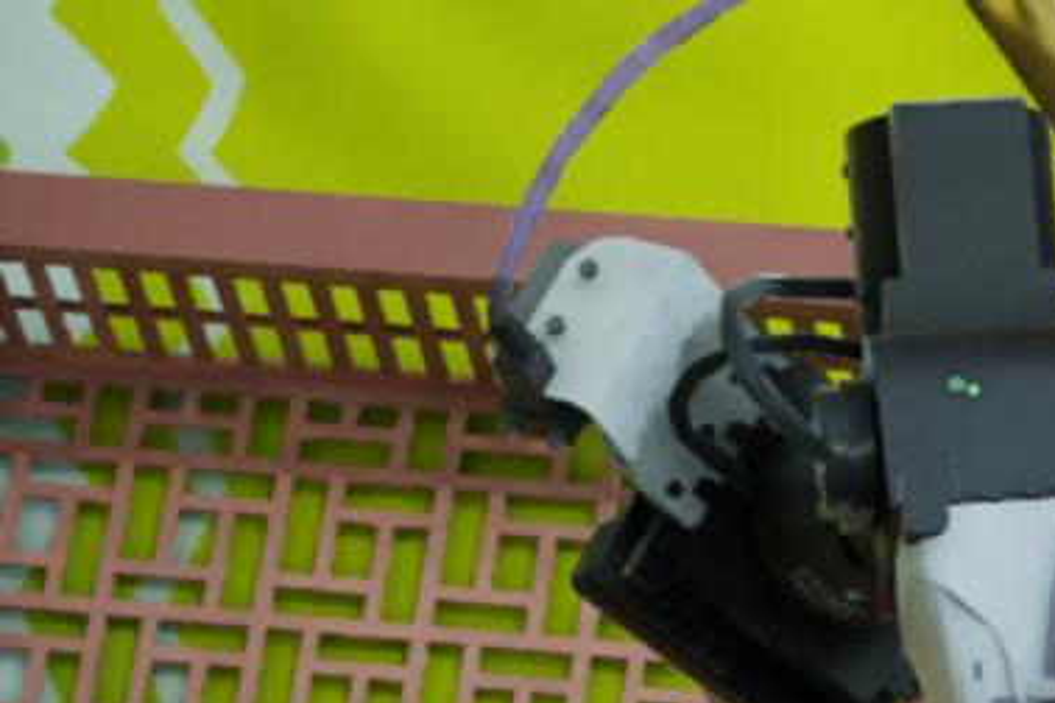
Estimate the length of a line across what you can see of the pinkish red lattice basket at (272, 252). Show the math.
Actual size ≈ 21.0 cm
Edges: (8, 486), (618, 486)
Size in the image = 618 - 8 = 610 px
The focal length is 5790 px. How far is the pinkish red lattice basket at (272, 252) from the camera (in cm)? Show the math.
Depth = focal length · actual size / size in the image = 5790 · 21.0 / 610 = 199.3 cm
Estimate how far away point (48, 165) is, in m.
2.106
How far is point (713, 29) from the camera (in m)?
2.090
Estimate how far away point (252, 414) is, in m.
1.964
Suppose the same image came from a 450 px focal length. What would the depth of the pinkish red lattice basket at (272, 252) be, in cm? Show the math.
Depth = focal length · actual size / size in the image = 450 · 21.0 / 610 = 15.5 cm
